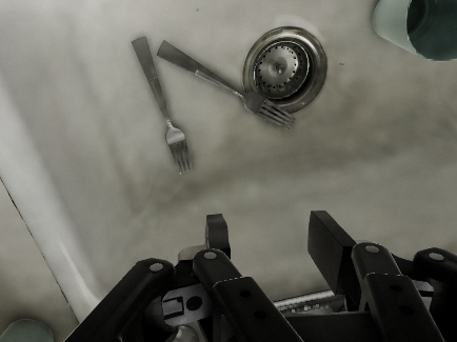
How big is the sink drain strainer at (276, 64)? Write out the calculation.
Real size ≈ 7.4 cm
Edges: (263, 51), (299, 88)
Size in pixels = √((299 − 263)² + (88 − 51)²) = 52 px
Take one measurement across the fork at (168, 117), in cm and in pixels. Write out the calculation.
Real size ≈ 18.5 cm
Edges: (140, 38), (187, 170)
Size in pixels = √((187 − 140)² + (170 − 38)²) = 140 px
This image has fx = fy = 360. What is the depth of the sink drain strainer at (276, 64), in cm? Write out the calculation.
Distance from the camera = focal length × real size / size in pixels = 360 × 7.4 / 52 = 51.2 cm
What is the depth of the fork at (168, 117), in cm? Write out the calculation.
Distance from the camera = focal length × real size / size in pixels = 360 × 18.5 / 140 = 47.6 cm
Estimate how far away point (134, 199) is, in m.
0.530
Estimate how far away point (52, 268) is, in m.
0.384
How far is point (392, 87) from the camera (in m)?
0.486
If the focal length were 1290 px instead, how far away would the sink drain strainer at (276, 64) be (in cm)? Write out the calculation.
Distance from the camera = focal length × real size / size in pixels = 1290 × 7.4 / 52 = 183.6 cm
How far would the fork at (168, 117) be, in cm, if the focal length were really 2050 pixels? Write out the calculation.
Distance from the camera = focal length × real size / size in pixels = 2050 × 18.5 / 140 = 270.9 cm
